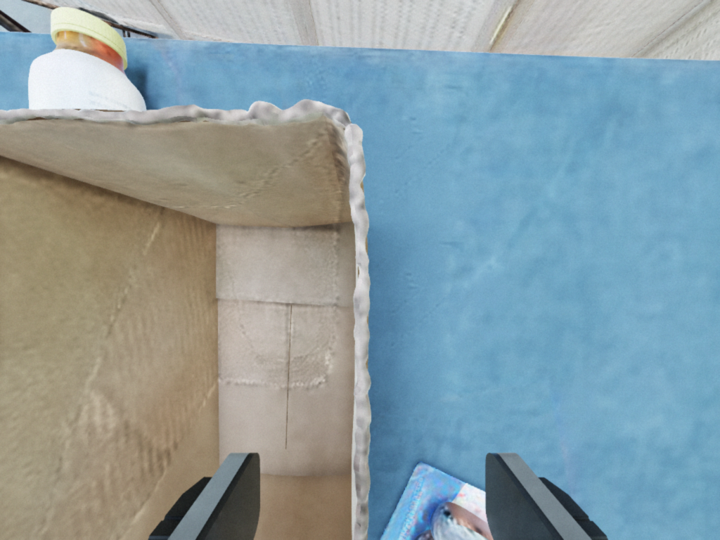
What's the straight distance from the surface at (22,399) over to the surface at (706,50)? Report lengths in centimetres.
119 cm
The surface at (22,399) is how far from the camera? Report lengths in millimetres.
101 mm
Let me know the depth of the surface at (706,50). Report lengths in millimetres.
597 mm
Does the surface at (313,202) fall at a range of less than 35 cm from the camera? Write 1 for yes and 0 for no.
1
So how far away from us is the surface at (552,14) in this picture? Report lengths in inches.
21 in
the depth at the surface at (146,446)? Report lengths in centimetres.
15 cm
